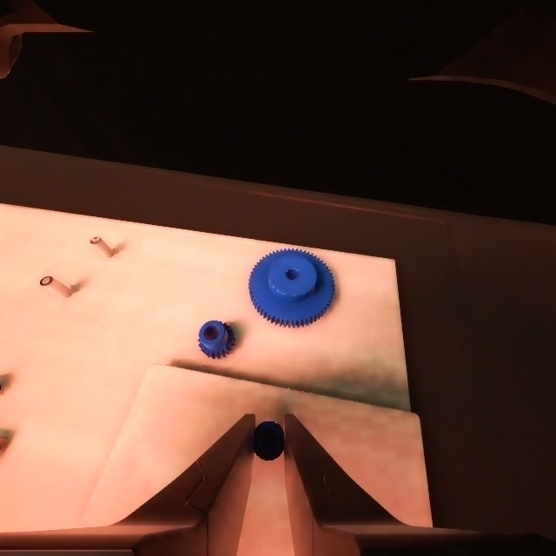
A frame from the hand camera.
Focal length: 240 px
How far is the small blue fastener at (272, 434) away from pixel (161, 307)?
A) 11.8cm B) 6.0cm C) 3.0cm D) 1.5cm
A
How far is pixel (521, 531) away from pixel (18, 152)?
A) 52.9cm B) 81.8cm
A
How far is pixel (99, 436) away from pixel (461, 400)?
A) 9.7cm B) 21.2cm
B
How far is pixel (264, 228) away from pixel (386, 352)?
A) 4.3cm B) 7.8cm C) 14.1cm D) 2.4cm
C
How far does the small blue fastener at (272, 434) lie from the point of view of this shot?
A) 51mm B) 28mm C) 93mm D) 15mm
C
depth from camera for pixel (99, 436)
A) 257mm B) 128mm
B
